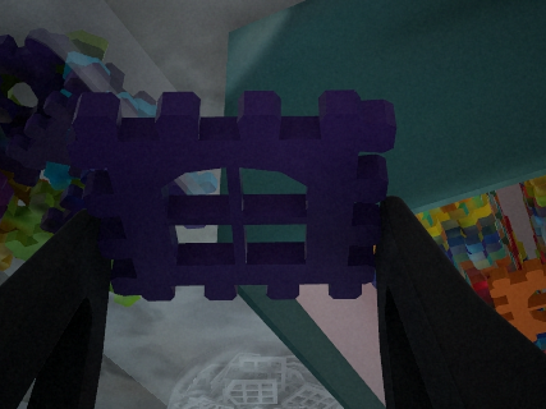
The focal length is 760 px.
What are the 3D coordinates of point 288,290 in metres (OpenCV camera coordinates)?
(0.003, 0.015, 0.136)

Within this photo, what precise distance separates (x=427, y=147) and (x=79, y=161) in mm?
93

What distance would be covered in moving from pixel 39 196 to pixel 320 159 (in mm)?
192

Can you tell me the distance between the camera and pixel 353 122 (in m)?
0.104

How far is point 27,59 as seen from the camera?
23.5 cm

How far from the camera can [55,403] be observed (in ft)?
0.381

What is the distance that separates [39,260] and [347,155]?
0.046 metres

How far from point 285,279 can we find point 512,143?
0.066 metres

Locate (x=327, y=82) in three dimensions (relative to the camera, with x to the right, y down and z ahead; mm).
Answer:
(15, -34, 208)

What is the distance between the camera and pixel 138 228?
12.2cm

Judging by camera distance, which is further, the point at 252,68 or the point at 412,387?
the point at 252,68

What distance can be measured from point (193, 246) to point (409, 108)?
7.9cm

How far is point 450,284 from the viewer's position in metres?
0.095

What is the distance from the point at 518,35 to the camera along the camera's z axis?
0.186 meters

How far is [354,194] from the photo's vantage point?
0.115 meters

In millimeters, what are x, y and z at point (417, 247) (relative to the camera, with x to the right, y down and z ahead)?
(20, 6, 105)

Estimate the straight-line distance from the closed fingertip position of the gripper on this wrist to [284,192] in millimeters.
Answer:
60

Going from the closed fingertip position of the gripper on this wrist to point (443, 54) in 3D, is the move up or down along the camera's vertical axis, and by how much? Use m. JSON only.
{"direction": "up", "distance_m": 0.043}

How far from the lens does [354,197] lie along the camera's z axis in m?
0.116

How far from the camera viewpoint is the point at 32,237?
0.289 metres

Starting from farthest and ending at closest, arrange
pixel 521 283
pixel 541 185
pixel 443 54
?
1. pixel 521 283
2. pixel 541 185
3. pixel 443 54

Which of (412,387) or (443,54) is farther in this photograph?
(443,54)

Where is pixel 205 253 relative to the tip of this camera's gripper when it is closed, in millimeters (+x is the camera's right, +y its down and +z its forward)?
(-6, 5, 1)

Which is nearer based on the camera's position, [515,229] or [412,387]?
[412,387]

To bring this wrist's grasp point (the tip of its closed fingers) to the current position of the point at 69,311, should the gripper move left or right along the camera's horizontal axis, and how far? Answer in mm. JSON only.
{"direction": "left", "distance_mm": 24}

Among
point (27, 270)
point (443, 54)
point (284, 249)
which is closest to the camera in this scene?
point (27, 270)

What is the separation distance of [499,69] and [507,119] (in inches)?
0.67
